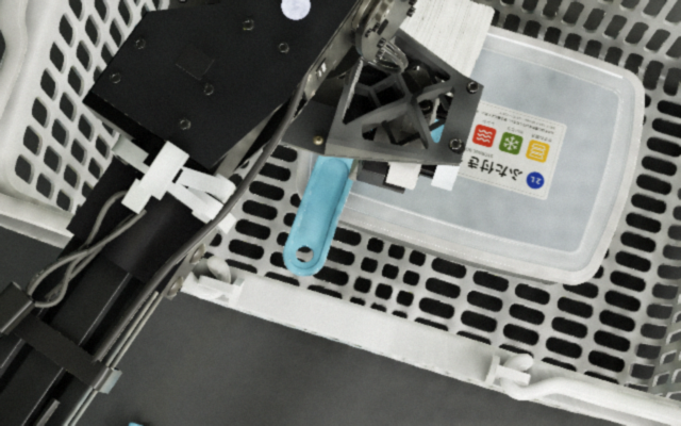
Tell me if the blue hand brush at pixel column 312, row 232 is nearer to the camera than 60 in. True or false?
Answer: True.
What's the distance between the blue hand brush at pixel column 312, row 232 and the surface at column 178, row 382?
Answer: 5.9 in.
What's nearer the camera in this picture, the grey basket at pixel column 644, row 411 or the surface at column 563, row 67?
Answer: The grey basket at pixel column 644, row 411.
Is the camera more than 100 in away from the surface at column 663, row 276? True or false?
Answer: False.
